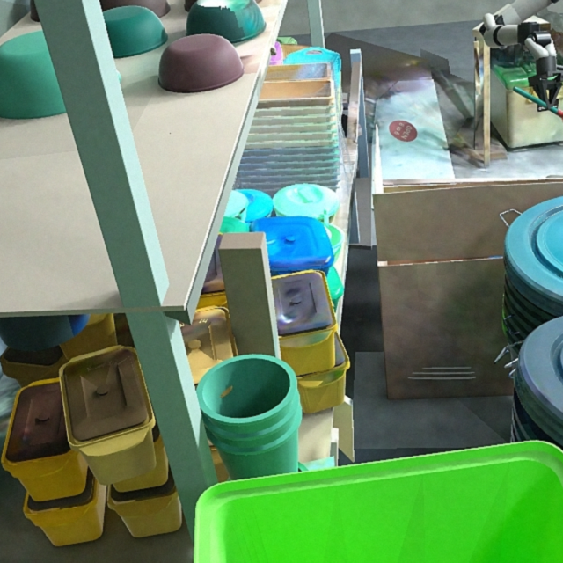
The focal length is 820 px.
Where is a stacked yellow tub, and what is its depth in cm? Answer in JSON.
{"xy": [83, 525], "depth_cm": 151.1}
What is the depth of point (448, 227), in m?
2.30
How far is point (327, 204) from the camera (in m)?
2.30
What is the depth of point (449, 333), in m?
2.50
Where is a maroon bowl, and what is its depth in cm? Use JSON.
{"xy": [208, 68], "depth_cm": 160.0}
